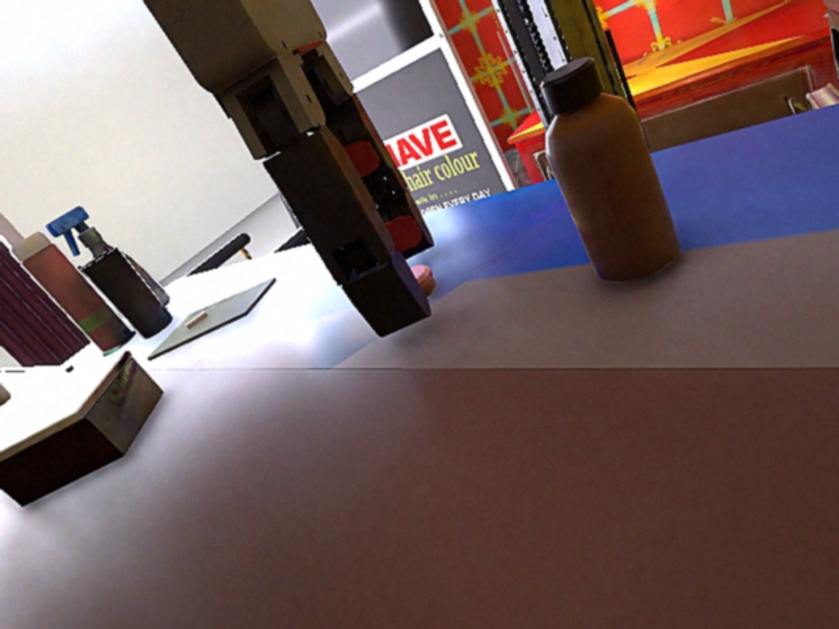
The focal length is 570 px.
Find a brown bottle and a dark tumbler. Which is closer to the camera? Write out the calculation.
Brown bottle: pixel (587, 138), depth ≈ 28.5 cm
Dark tumbler: pixel (126, 279), depth ≈ 76.3 cm
Depths: 28.5 < 76.3
Closer: brown bottle
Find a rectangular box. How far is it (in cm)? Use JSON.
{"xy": [81, 408], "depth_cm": 46.9}
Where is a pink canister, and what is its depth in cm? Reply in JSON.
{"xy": [71, 283], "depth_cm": 79.5}
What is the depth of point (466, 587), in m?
0.21
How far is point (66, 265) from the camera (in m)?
0.80
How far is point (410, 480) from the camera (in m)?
0.28
